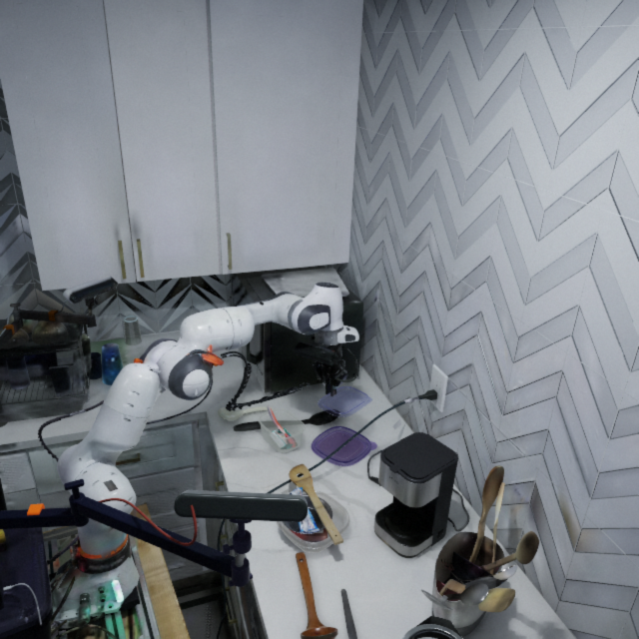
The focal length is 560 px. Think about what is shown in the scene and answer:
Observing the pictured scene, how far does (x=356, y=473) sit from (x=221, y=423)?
0.496 metres

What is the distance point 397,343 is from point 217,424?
664 mm

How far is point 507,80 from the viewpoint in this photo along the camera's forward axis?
1.228 meters

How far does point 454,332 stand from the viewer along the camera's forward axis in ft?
5.118

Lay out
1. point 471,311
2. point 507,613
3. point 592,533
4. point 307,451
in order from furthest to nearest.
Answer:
1. point 307,451
2. point 471,311
3. point 507,613
4. point 592,533

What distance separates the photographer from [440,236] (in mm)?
1566

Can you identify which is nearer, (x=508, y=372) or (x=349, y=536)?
(x=508, y=372)

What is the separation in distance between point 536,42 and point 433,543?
1177mm

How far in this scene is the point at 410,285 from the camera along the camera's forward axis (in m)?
1.775

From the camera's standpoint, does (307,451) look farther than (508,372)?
Yes

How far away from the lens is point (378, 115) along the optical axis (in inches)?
72.51

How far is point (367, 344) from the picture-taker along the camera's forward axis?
2.168 metres

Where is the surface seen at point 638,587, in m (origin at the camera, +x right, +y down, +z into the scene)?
(0.591, 0.496, 1.045)

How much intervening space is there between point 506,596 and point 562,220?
2.384ft

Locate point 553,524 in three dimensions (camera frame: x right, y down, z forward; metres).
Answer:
(0.519, 0.455, 1.253)

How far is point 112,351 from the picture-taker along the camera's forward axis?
80.20 inches

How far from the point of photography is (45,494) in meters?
1.906
